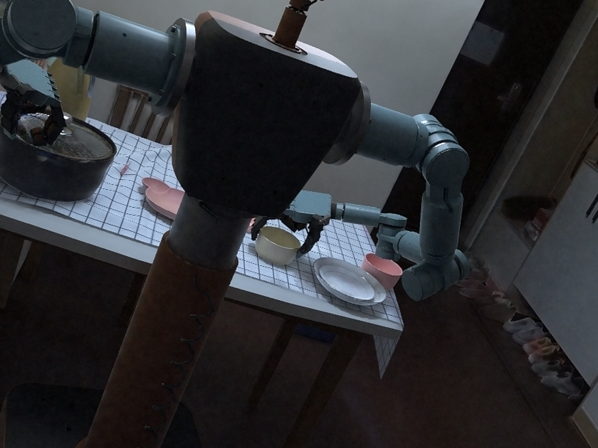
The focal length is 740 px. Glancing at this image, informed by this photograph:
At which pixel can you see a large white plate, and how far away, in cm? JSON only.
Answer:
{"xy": [317, 264], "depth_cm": 186.7}

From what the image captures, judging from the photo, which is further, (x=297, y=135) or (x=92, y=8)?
(x=92, y=8)

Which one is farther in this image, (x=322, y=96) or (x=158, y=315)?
(x=158, y=315)

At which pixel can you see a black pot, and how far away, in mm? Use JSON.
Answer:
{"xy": [33, 170], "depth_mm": 1598}

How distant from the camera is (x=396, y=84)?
113.63 inches

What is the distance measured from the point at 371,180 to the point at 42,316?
1.371 m

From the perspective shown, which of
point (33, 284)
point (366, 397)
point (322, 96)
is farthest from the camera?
point (366, 397)

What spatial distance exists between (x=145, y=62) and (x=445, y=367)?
2492 millimetres

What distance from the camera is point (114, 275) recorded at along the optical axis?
291.6 cm

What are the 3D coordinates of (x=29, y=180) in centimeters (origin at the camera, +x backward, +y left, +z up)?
(-161.0, 58.0, 9.3)

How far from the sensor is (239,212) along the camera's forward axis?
134.3cm

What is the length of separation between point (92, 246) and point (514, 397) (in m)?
2.371

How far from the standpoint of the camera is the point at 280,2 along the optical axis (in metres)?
2.718

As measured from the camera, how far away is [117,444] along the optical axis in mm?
1538

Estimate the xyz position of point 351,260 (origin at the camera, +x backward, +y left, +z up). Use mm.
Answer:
(-2057, -145, -102)

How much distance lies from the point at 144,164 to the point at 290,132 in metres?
0.887

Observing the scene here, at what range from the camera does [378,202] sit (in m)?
3.085

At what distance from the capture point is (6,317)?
2.420 m

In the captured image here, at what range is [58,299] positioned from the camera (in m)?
2.621

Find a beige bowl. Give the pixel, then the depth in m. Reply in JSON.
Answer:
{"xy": [276, 248], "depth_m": 1.808}
